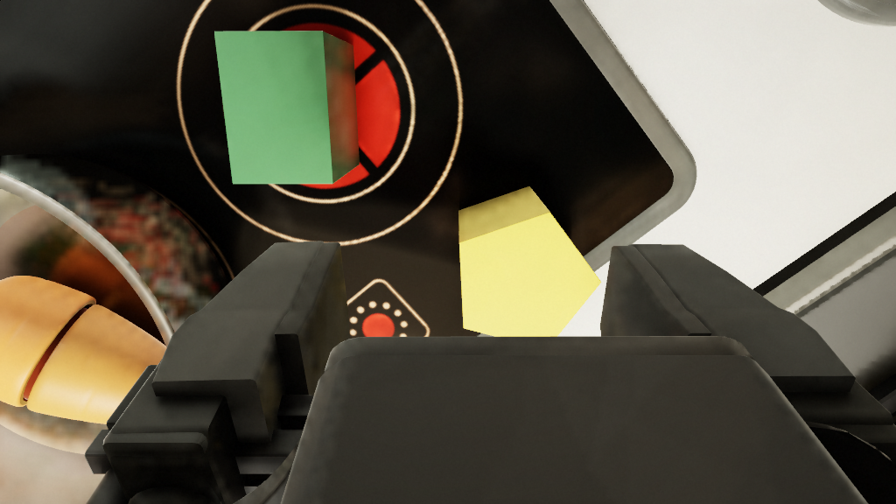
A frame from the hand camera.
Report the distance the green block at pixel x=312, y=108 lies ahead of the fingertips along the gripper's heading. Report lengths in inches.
1.7 inches.
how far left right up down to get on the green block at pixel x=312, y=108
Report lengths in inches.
Left 1.5 inches, then up 1.0 inches.
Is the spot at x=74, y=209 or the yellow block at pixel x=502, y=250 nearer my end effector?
The yellow block at pixel x=502, y=250.
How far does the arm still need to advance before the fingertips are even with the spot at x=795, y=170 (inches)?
3.0 inches.
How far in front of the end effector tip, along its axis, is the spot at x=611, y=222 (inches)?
2.8 inches.
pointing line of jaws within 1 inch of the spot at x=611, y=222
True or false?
False.
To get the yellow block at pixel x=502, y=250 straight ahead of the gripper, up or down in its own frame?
Down.
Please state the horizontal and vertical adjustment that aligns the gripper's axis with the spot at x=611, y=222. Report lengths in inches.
Right 1.9 inches, then down 0.8 inches.
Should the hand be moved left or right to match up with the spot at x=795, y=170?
Right.
